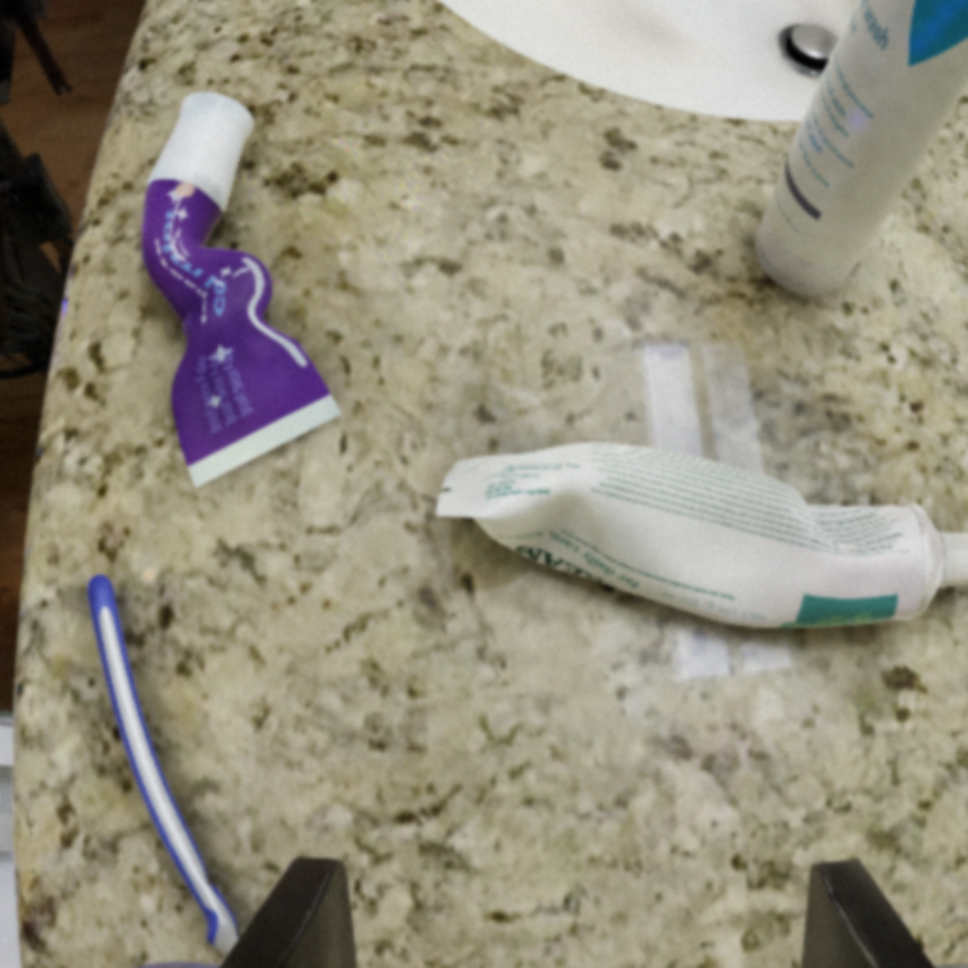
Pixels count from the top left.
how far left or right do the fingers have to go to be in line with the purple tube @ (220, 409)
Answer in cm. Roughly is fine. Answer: left by 11 centimeters
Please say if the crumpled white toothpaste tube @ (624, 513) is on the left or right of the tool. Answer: right
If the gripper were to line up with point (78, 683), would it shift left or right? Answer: left
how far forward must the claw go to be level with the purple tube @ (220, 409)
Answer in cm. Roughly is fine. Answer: ~15 centimeters
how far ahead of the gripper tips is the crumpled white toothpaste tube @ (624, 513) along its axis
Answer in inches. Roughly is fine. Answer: ~5 inches
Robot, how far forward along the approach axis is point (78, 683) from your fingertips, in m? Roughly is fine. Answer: ~0.12 meters
